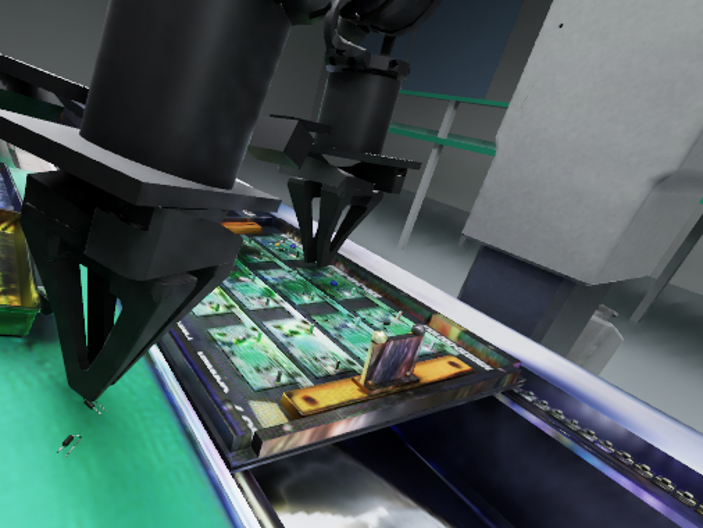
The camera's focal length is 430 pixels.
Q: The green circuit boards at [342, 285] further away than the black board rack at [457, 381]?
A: Yes.
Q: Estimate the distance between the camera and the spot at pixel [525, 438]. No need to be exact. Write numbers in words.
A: Thirty-six centimetres.
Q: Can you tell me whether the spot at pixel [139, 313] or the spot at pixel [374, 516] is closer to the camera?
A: The spot at pixel [139, 313].
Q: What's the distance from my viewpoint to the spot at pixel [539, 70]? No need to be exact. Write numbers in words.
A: Sixty-two centimetres.
